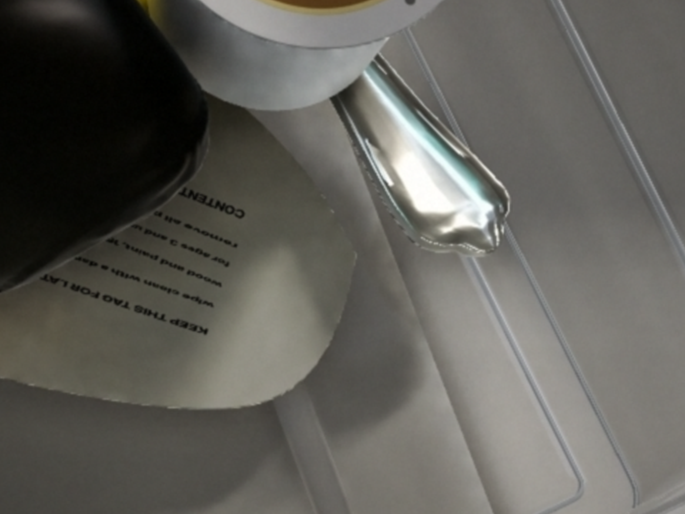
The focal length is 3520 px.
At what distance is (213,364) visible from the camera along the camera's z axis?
0.557 metres

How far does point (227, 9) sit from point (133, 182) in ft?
0.099

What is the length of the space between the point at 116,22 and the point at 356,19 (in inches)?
1.40

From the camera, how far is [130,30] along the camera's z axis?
0.517 meters

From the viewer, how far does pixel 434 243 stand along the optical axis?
0.550 meters

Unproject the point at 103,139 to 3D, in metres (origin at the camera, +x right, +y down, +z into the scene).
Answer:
(-0.035, -0.017, 0.513)

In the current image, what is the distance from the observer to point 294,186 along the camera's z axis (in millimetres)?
565

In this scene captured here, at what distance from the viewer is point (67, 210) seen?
516mm

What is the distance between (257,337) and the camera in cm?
55.8

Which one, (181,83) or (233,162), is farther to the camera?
(233,162)

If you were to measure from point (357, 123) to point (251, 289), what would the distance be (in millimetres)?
31

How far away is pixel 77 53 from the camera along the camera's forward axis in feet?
1.678

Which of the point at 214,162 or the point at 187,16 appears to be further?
the point at 214,162

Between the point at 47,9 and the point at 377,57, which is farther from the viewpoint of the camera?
the point at 377,57

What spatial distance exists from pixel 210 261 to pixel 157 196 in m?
0.040

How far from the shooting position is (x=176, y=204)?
1.849ft

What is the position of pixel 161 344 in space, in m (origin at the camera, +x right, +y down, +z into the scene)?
(-0.029, 0.014, 0.557)
